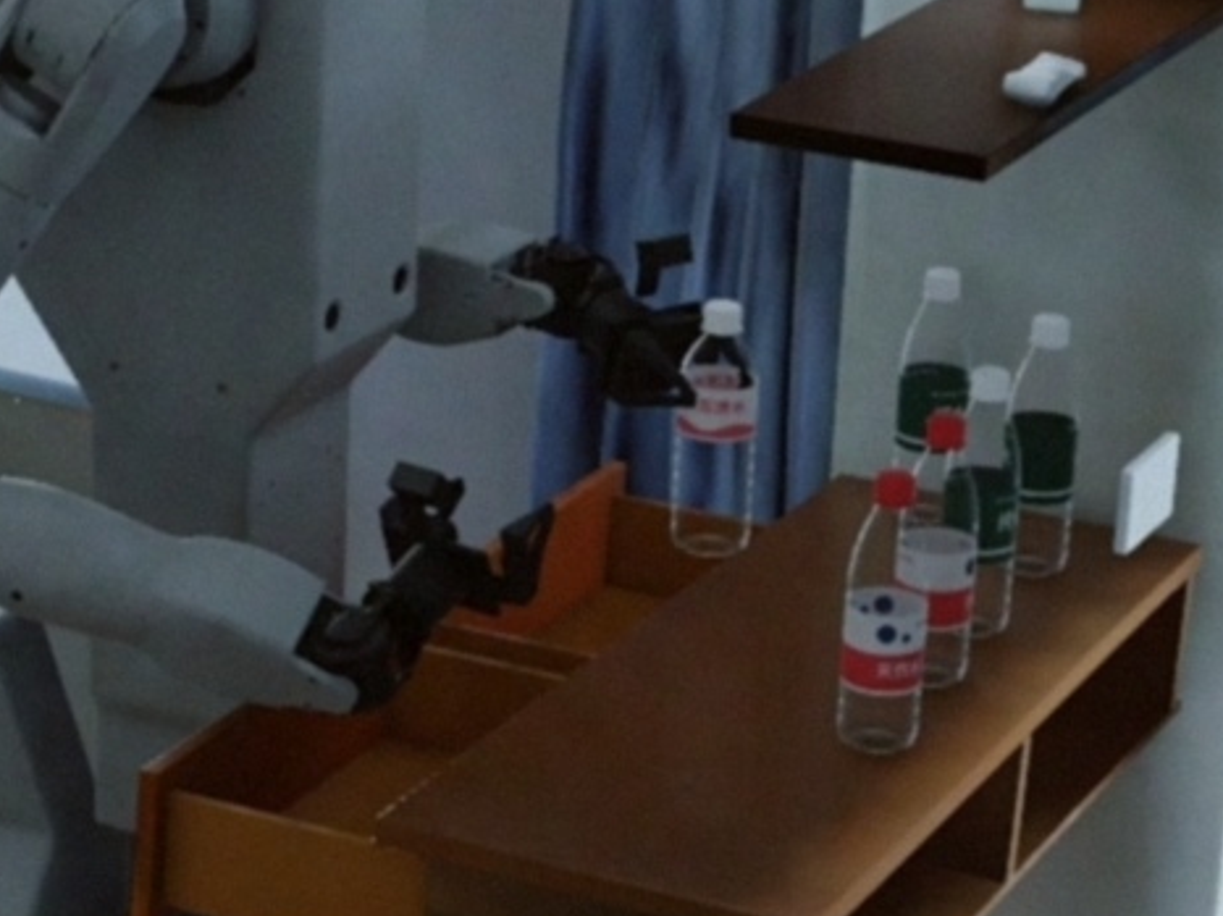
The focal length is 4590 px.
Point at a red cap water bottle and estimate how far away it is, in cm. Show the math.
Location: (896, 644)
Edge pixels: (874, 752), (894, 509)
Apparent size = √((894 − 874)² + (752 − 509)²) = 244 px
Actual size ≈ 19.7 cm
Distance from the camera = focal length × actual size / apparent size = 4590 × 19.7 / 244 = 370.6 cm
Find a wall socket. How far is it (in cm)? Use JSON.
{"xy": [1137, 507], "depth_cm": 384.4}
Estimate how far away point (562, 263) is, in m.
3.941
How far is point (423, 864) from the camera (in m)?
3.508
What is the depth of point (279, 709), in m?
3.748
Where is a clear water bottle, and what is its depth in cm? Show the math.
Location: (717, 439)
Edge pixels: (708, 556), (722, 336)
Apparent size = √((722 − 708)² + (556 − 336)²) = 220 px
Actual size ≈ 18.9 cm
Distance from the camera = focal length × actual size / apparent size = 4590 × 18.9 / 220 = 394.3 cm
